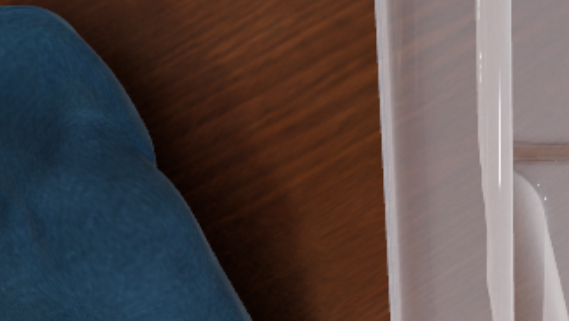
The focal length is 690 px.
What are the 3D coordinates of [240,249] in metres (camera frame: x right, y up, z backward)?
(-0.013, -0.030, -0.250)

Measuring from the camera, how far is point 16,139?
19.5cm

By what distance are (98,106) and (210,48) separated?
0.050m

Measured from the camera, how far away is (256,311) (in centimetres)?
25.0

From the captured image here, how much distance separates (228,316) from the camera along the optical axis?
214 mm

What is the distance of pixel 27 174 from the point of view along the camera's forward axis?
0.645 feet

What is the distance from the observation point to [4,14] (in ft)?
0.701

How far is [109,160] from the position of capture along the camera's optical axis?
0.701 ft

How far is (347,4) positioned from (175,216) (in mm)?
91

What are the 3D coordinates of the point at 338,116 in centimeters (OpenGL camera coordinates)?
(1.9, 1.5, -24.3)

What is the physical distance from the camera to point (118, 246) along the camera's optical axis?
0.653ft

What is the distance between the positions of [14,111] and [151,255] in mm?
51

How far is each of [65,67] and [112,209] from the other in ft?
0.143

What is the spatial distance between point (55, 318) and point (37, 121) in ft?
0.165

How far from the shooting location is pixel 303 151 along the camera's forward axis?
0.805 ft

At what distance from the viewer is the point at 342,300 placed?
0.805ft

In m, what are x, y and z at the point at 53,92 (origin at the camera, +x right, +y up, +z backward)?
(-0.061, 0.019, -0.205)
